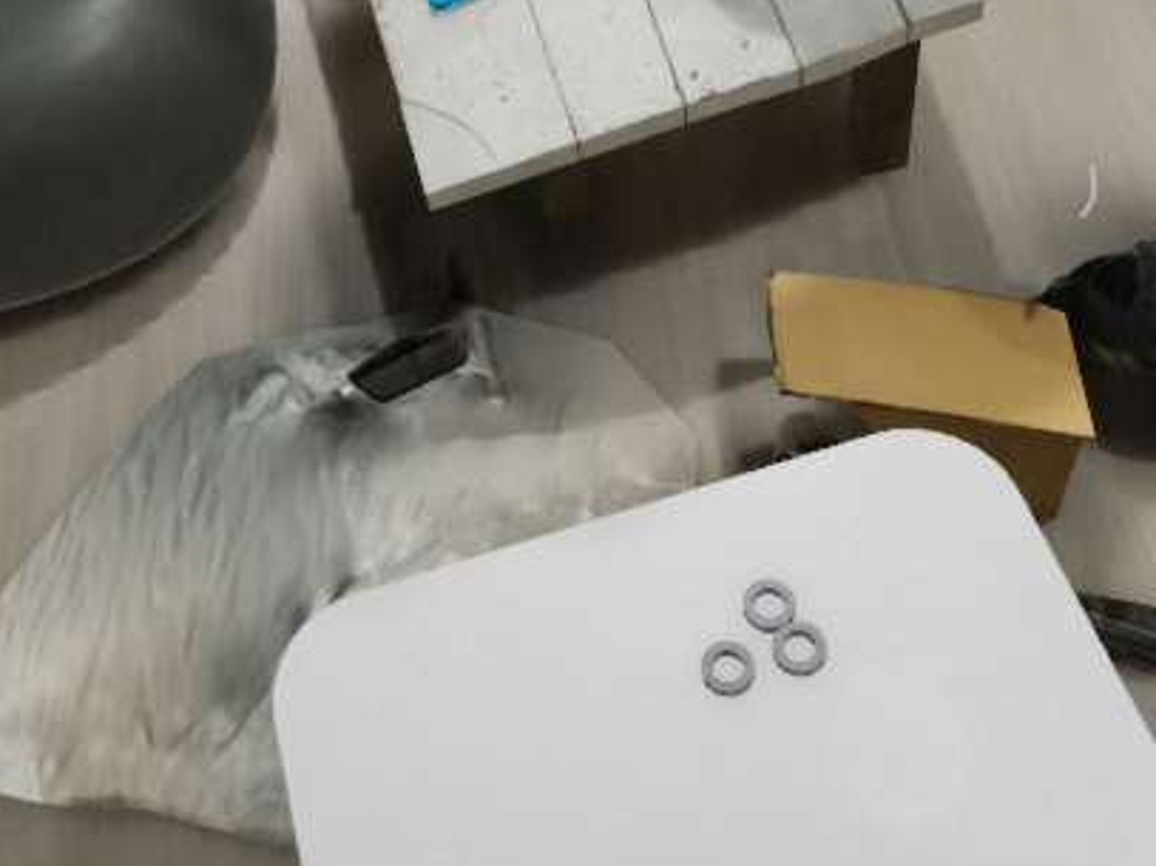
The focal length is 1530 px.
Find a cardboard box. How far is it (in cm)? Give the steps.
Position in the image: (864, 350)
Endpoints: (767, 282), (1093, 432)
Span in the image = √((1093 − 767)² + (432 − 282)²) = 359 px
Real span ≈ 21.4 cm
Depth = focal length × real span ÷ span in the image = 1530 × 21.4 ÷ 359 = 91.2 cm
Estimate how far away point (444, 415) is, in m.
1.08
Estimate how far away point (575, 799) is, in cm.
73.4
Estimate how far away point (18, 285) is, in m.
1.15
